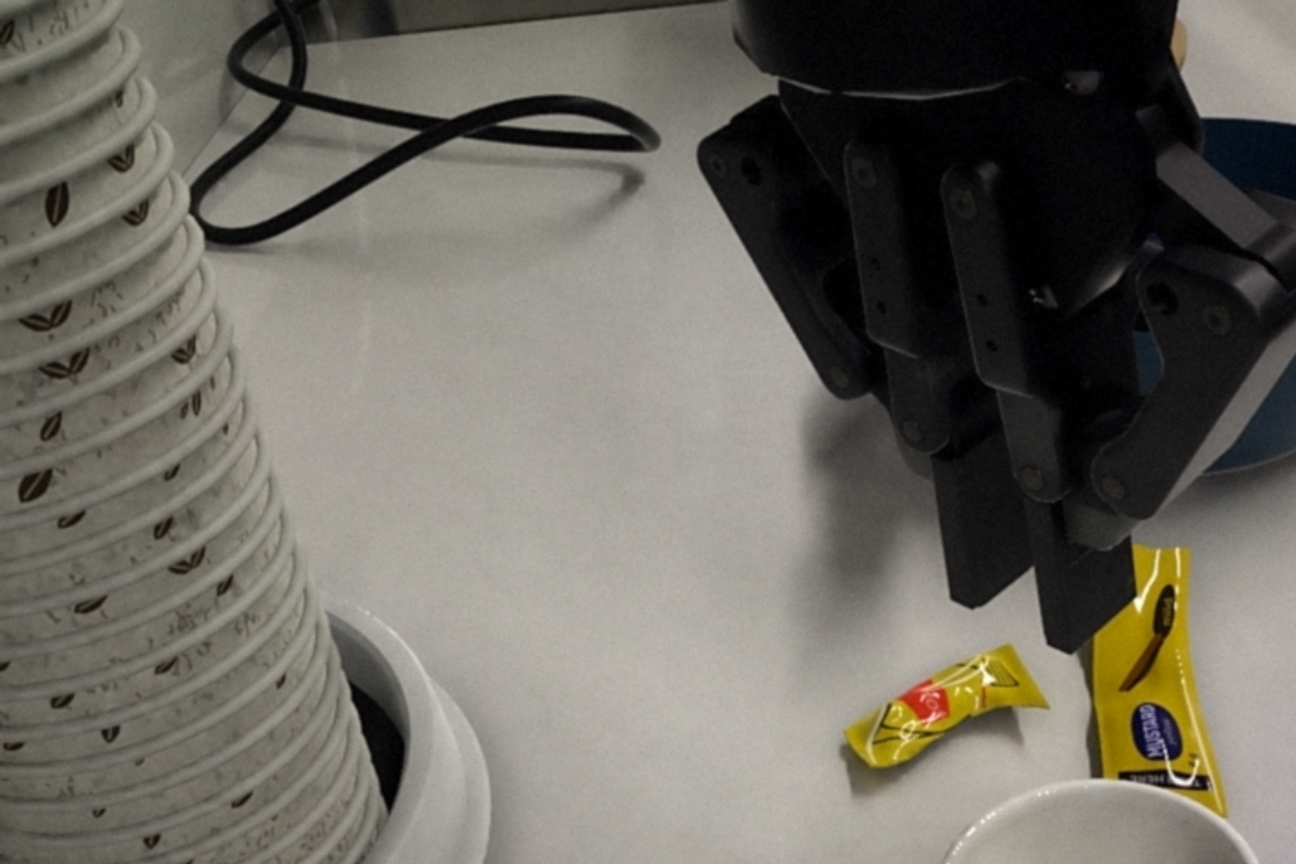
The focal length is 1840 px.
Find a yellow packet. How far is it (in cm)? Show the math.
Position in the image: (906, 733)
Endpoints: (849, 743), (1031, 675)
Apparent size = sqrt((1031 - 849)^2 + (743 - 675)^2) = 194 px
Actual size: about 5.3 cm
Distance from the camera = focal length * actual size / apparent size = 1840 * 5.3 / 194 = 50.3 cm
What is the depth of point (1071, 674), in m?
0.506
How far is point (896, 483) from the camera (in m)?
0.601
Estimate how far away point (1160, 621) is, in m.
0.505
